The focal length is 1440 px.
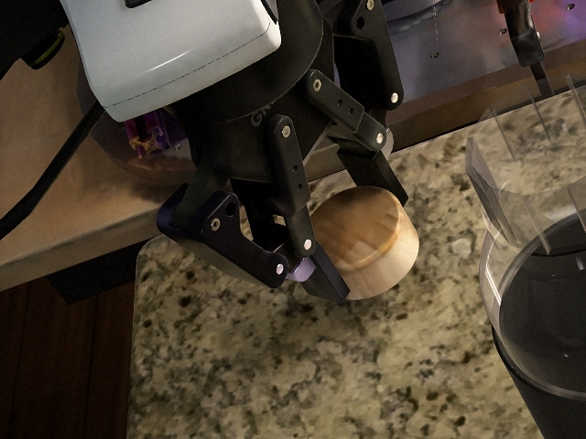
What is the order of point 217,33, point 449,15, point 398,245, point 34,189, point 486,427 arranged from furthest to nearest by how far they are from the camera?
point 449,15, point 398,245, point 486,427, point 34,189, point 217,33

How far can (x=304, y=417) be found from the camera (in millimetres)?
636

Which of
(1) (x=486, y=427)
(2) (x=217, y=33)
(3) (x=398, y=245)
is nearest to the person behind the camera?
(2) (x=217, y=33)

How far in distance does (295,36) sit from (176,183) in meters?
0.339

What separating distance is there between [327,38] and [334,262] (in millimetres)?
102

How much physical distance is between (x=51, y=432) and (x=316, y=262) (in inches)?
59.59

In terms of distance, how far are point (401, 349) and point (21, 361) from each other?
1.631 m

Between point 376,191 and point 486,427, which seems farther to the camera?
point 376,191

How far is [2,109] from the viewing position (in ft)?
3.305

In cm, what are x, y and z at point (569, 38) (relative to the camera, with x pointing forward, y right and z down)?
(79.7, 15.3, -10.0)

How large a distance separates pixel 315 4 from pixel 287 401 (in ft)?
0.615

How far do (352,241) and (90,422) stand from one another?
146.5 centimetres

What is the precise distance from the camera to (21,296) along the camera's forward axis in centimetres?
230.0

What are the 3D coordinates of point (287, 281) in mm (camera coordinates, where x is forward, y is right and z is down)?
(698, -3, 30)

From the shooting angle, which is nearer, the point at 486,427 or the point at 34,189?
the point at 34,189

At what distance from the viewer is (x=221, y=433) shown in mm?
650

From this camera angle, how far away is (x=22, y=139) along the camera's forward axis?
97.2 cm

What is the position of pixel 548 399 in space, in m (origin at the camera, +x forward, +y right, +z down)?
(0.386, 0.069, 0.048)

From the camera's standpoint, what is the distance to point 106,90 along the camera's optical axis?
0.469m

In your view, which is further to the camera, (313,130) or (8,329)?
(8,329)

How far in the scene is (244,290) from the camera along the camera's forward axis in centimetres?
70.6

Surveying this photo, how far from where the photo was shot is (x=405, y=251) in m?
0.640

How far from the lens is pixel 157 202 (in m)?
0.867
